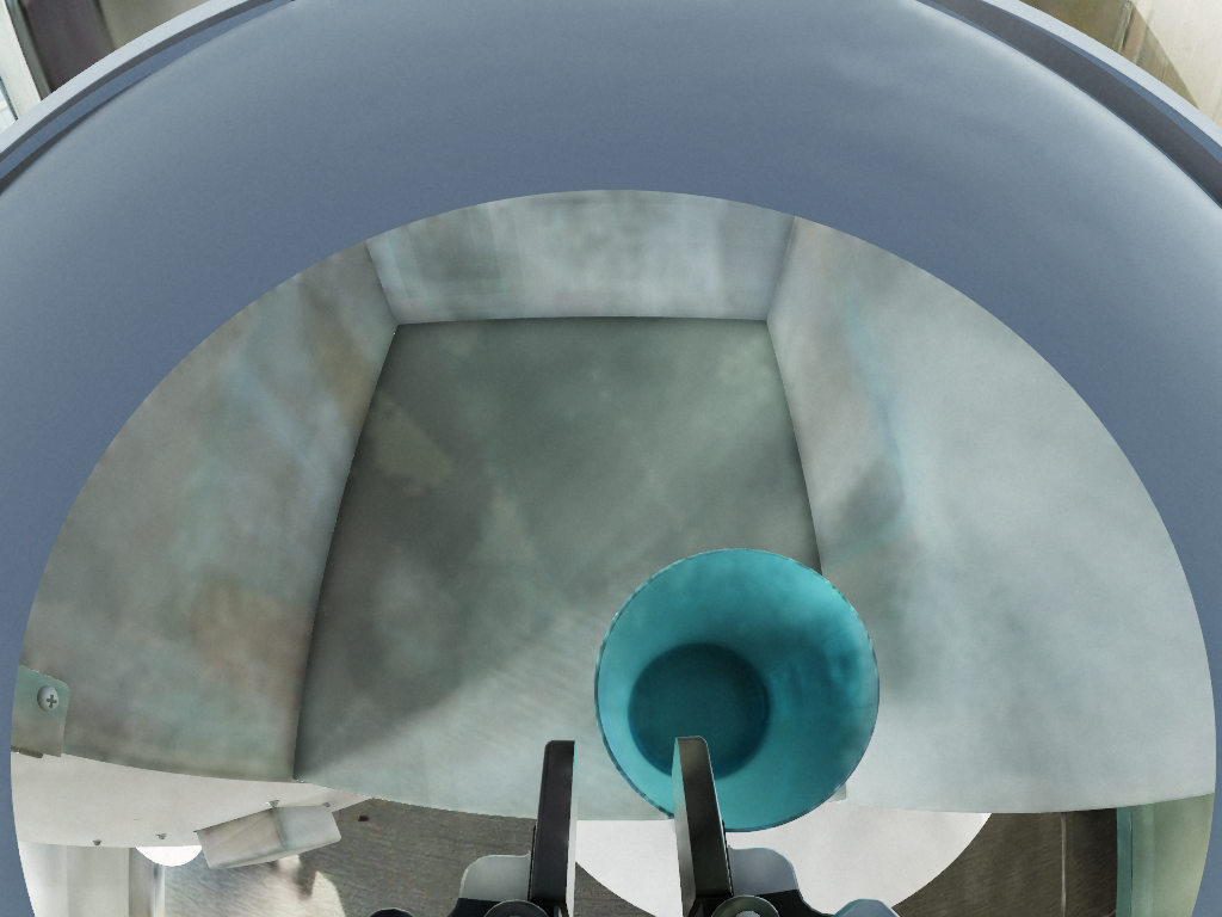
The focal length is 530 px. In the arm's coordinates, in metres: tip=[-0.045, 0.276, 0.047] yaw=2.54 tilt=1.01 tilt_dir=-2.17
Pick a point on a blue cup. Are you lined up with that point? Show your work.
Blue cup: at (783, 752)
Going straight down, the gripper lands at: (622, 759)
Gap right in the image ≈ 0.057 m
Gap up in the image ≈ -0.001 m
Image right, in the arm's axes = (cos(yaw), sin(yaw)) = (cos(2.54), sin(2.54)) = (-0.824, 0.566)
Image up, in the arm's axes = (-sin(yaw), cos(yaw)) = (-0.566, -0.824)
Move = gap right · image right + gap up · image up = 0.057 · (-0.824, 0.566) + (-0.001) · (-0.566, -0.824) = (-0.046, 0.033) m
Target = tip + move = (-0.045, 0.276) + (-0.046, 0.033) = (-0.091, 0.309) m
Distance to move = √((-0.046)² + 0.033²) = 0.057 m
Lined up (within 0.02 m)? 0.057 ≥ 0.02, so no
